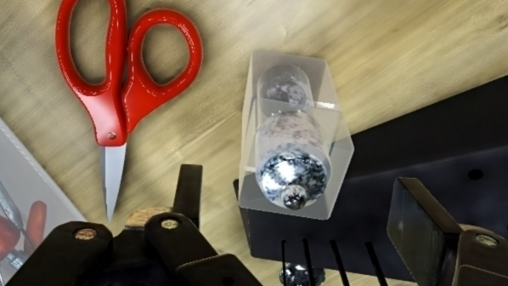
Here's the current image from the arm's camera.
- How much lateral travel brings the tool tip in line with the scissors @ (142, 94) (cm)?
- 6.7 centimetres to the left.
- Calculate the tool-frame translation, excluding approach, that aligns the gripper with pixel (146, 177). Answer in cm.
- 7.2 centimetres to the left / 4.9 centimetres down.
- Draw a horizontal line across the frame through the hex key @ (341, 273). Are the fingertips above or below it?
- Above.
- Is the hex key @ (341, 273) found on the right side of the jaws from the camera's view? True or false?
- True.
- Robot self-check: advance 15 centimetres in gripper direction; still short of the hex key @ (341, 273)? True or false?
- False.
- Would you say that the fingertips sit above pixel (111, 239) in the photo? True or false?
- True.
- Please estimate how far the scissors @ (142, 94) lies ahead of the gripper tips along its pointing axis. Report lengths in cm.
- 9.3 centimetres.
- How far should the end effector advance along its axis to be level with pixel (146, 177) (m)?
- 0.119 metres.
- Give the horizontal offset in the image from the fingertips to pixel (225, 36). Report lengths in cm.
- 2.3 centimetres to the left.
